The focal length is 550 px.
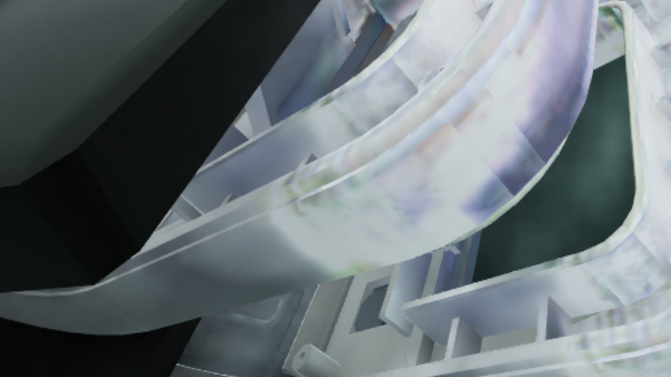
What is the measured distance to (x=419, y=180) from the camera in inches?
1.37

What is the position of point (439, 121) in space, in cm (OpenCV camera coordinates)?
(0.7, -0.4, 3.3)

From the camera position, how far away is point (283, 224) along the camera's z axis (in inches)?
1.68

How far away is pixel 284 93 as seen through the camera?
0.079 m

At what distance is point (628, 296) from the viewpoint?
5.7cm

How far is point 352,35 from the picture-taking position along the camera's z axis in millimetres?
94

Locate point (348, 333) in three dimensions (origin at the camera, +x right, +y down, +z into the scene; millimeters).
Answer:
(4, 23, 93)

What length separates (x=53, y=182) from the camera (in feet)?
0.078

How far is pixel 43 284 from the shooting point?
2.8cm

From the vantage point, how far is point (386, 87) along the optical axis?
0.146 ft

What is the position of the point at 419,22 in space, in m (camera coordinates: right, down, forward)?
(0.008, -0.014, 0.044)

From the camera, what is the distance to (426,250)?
0.039 metres
